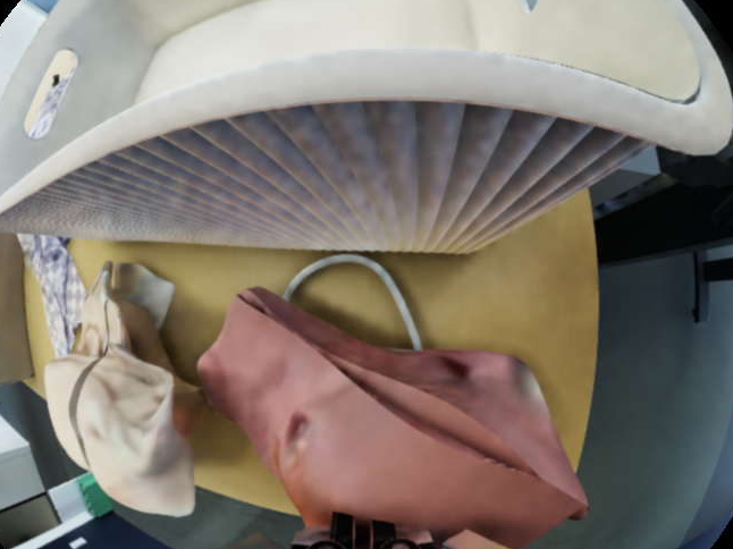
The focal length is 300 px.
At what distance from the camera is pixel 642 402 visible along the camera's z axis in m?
0.77

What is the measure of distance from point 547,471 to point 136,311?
26.9 cm

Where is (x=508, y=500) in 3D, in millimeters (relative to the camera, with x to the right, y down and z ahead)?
(44, 68, 67)

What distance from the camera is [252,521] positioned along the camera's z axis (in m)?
0.99

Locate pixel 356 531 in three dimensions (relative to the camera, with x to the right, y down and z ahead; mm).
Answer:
(-3, 90, 80)

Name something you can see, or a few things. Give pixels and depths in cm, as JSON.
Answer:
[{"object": "pinkish red cloth", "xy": [427, 417], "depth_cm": 9.3}, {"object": "cream clothing", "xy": [140, 413], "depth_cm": 10.1}, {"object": "white storage container", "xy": [165, 61], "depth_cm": 23.7}]

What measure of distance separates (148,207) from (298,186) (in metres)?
0.05

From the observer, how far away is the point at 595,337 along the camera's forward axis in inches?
6.20

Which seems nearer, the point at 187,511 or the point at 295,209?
the point at 295,209

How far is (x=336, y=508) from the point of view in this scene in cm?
8.2

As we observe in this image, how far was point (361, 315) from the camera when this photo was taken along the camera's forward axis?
0.18m

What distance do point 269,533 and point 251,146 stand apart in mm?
1577

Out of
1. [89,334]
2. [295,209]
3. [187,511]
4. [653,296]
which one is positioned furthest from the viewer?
[653,296]

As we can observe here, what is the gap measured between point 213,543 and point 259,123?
1.93 meters

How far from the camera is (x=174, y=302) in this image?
0.689 feet

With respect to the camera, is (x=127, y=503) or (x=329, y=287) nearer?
(x=127, y=503)

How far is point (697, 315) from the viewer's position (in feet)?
2.25

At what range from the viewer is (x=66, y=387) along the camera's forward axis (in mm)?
123
